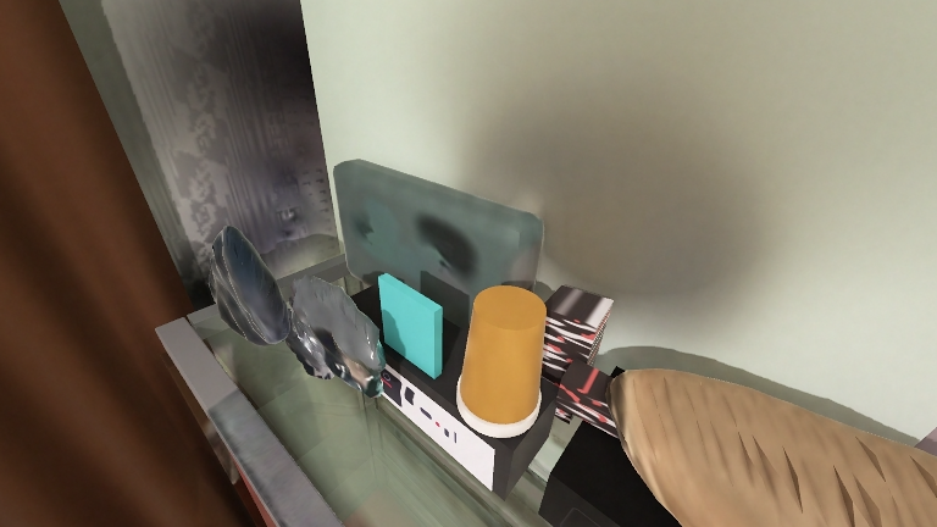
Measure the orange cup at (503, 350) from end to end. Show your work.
Actual span ≈ 16.3 cm
Endpoints: (494, 436), (511, 286)
Span in pixels = √((511 − 494)² + (436 − 286)²) = 151 px
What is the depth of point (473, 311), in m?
0.347
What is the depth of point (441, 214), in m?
0.534
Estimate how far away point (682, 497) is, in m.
0.295
